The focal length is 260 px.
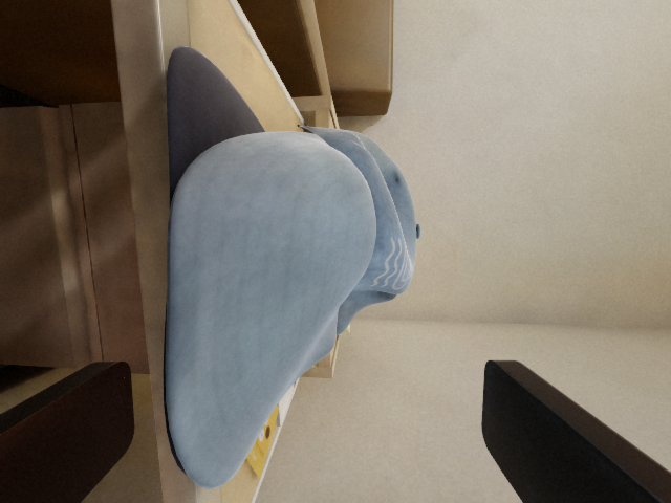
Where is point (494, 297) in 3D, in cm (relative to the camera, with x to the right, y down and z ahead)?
(53.5, 15.4, 86.6)

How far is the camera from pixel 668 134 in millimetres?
782

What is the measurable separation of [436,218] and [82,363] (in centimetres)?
91.5

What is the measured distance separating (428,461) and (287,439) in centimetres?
19.9

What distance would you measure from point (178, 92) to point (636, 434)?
2.241 ft

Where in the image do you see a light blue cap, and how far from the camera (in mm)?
[266,285], 77 mm

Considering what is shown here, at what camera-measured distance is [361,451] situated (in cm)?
36.2

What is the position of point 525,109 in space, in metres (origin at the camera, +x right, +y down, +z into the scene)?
(0.602, -0.449, 0.813)

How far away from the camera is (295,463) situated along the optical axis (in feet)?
1.121

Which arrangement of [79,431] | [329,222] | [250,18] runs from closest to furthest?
[79,431], [329,222], [250,18]

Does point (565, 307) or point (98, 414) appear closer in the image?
point (98, 414)

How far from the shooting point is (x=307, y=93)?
512 millimetres

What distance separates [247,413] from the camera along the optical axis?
0.317 feet

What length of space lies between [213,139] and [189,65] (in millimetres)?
25

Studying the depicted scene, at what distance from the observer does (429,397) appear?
18.84 inches

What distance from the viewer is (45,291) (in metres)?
0.389

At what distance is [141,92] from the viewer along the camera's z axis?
0.097m

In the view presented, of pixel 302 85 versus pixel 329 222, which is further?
pixel 302 85
